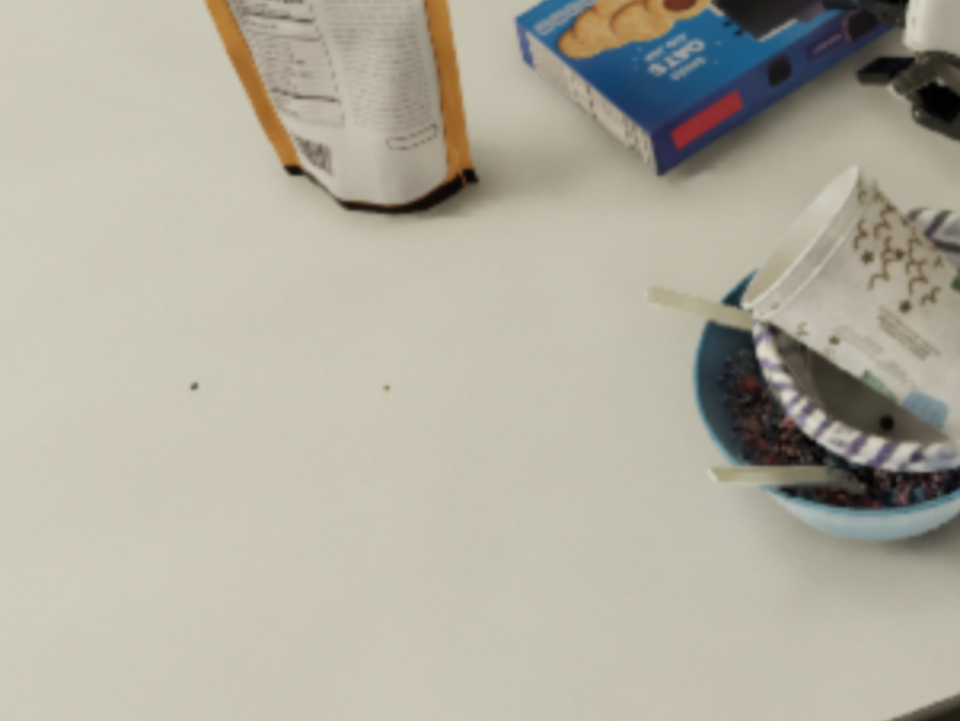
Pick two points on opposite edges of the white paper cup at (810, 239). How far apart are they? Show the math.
Actual span ≈ 8.2 cm
Opposite edges: (753, 308), (864, 175)
Span in pixels = √((864 - 753)² + (308 - 175)²) = 173 px
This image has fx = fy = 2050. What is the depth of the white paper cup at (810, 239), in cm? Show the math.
Distance = focal length × actual span / span in pixels = 2050 × 8.2 / 173 = 97.2 cm
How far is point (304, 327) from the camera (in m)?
1.183
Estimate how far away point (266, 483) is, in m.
1.107
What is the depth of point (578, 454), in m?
1.093
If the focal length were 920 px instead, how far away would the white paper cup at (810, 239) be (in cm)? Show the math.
Distance = focal length × actual span / span in pixels = 920 × 8.2 / 173 = 43.6 cm
